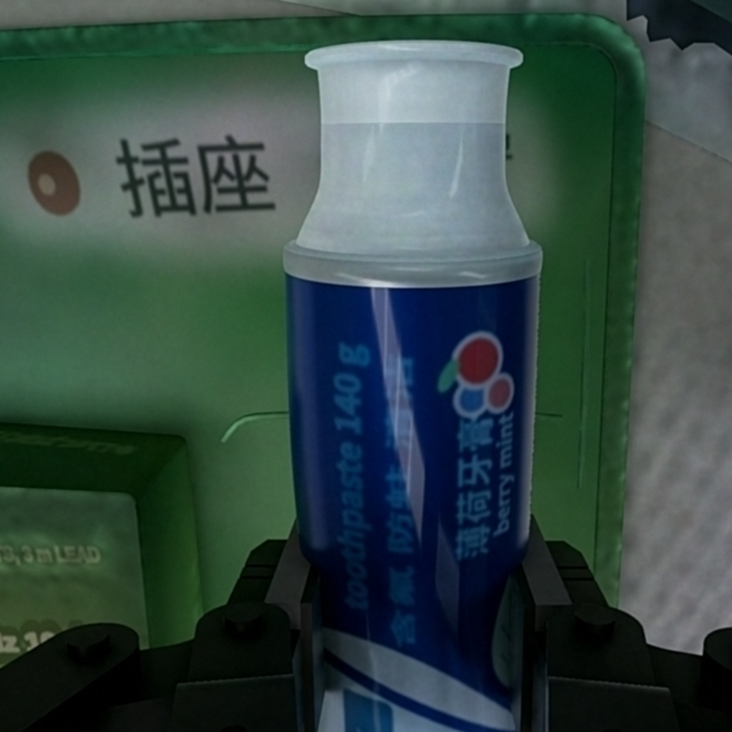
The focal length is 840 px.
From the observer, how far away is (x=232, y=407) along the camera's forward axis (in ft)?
0.722

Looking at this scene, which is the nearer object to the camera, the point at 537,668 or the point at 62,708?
the point at 62,708

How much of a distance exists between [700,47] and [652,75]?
13 mm

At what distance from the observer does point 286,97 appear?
0.204 meters

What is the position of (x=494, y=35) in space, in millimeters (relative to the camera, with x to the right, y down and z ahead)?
(30, -78, 198)

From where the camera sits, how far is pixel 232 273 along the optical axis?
21.3cm

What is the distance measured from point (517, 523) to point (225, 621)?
4.5 centimetres

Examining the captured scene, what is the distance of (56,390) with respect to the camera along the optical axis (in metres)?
0.221

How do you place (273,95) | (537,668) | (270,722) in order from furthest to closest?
(273,95)
(537,668)
(270,722)

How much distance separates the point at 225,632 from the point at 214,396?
119 millimetres

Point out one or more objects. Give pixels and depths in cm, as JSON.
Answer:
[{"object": "toothpaste tube", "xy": [411, 189], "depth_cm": 10.8}]

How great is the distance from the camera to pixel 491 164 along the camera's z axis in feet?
0.369

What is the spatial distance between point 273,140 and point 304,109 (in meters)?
0.011

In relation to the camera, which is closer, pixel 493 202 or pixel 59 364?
pixel 493 202

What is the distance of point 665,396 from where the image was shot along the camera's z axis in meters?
0.217

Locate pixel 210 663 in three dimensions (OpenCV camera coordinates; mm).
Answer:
(-18, 35, 98)

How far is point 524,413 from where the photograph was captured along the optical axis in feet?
0.390

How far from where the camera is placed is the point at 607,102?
20.1 cm
